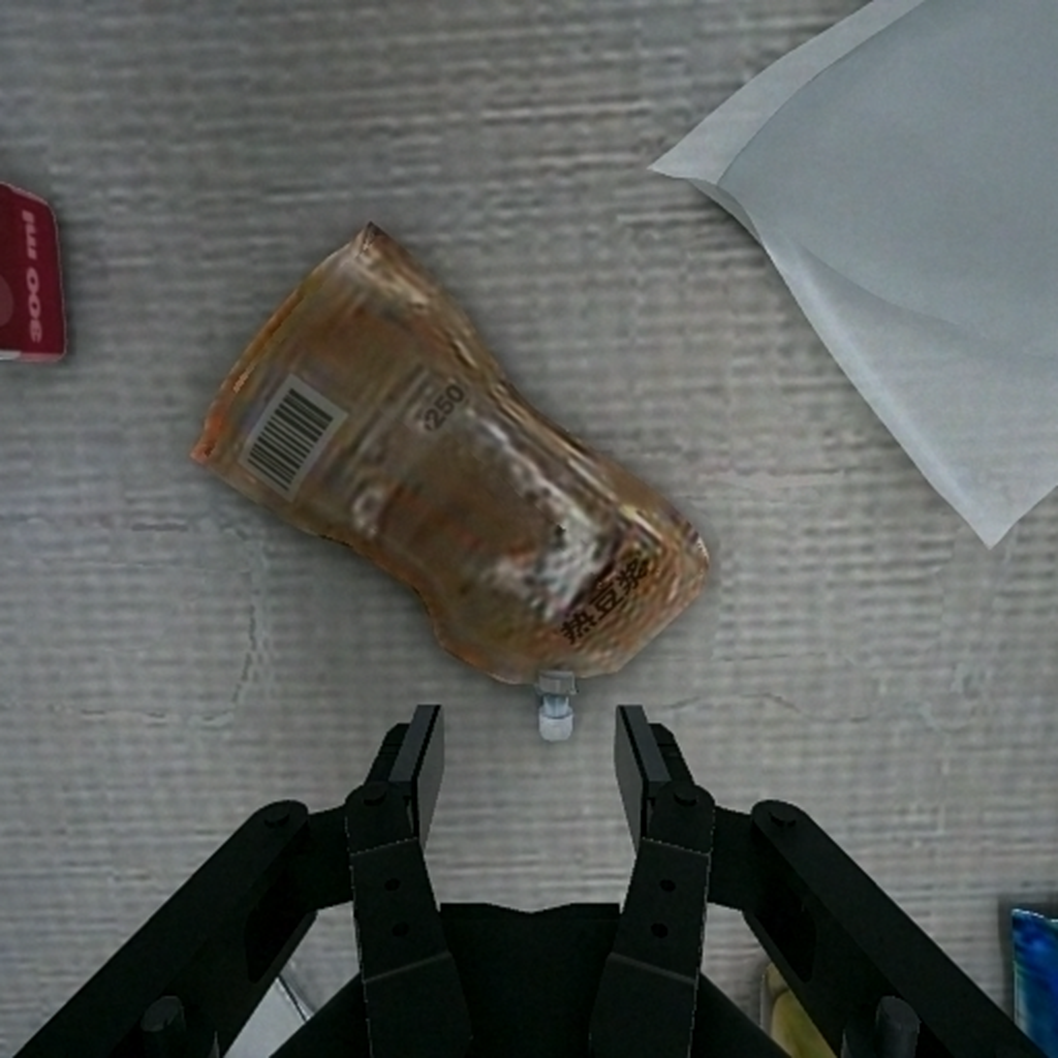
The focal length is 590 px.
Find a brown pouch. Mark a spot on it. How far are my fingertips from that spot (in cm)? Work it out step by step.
Where the fingertips would meet: at (529, 741), depth ≈ 16.9 cm
Brown pouch: at (459, 494), depth ≈ 20.5 cm
Forward = object depth - fingertip depth = 20.5 - 16.9 = 3.6 cm
Right of the fingertips ≈ -2.4 cm
Down from the fingertips ≈ -7.2 cm
Distance = √(forward² + right² + down²) = √(3.6² + (-2.4)² + (-7.2)²) = 8.4 cm
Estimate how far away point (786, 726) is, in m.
0.259
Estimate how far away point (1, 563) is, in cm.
24.7
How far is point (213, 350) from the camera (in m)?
0.227
